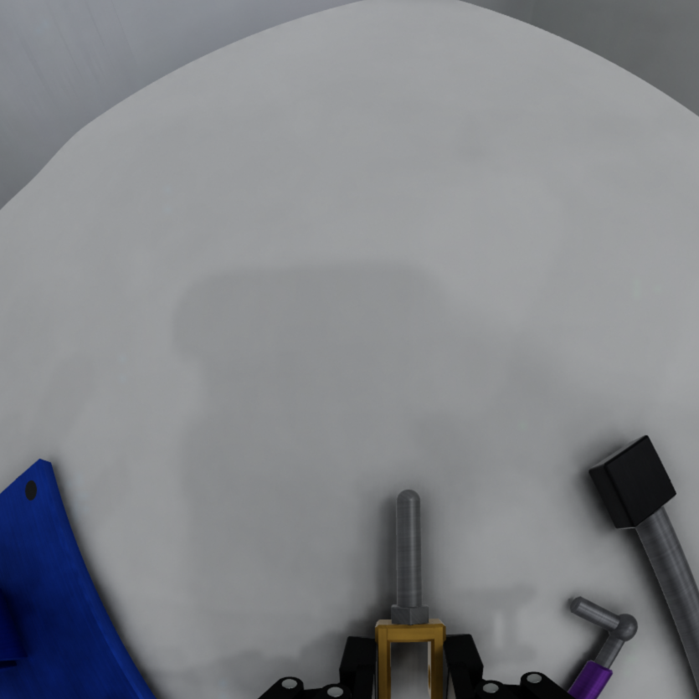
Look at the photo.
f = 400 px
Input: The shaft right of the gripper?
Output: yes
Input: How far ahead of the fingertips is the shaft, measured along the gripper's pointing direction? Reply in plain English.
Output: That'd be 1.0cm.
